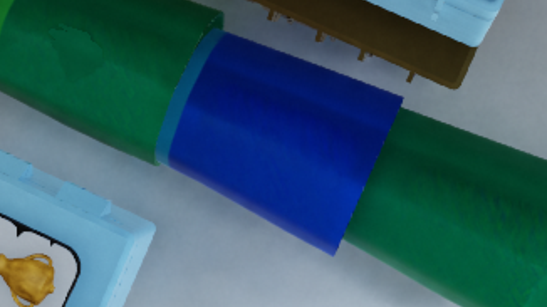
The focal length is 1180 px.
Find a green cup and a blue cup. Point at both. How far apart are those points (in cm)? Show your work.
Green cup: pixel (507, 230), depth ≈ 58.4 cm
Blue cup: pixel (319, 124), depth ≈ 59.9 cm
Offset across the image ≈ 10.6 cm
Depth offset = 59.9 - 58.4 = 1.5 cm
Total distance = √(offset across the image² + depth offset²) = √(10.6² + 1.5²) = 10.7 cm
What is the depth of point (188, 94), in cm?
60.8
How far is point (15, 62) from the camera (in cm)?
62.3
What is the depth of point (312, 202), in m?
0.60
